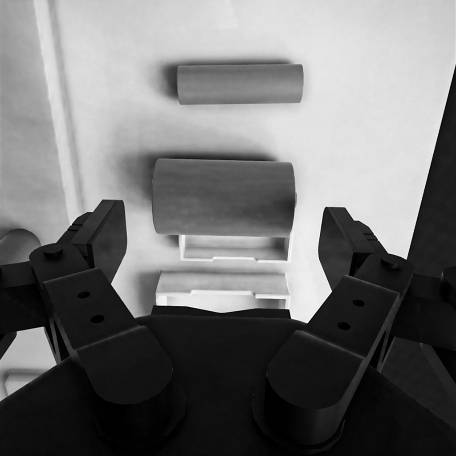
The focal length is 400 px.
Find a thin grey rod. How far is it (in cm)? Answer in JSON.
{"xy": [251, 79], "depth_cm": 15.7}
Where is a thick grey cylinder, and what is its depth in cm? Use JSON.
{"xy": [243, 207], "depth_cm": 16.1}
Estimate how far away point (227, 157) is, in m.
0.186
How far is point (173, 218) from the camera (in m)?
0.163
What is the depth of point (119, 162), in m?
0.187
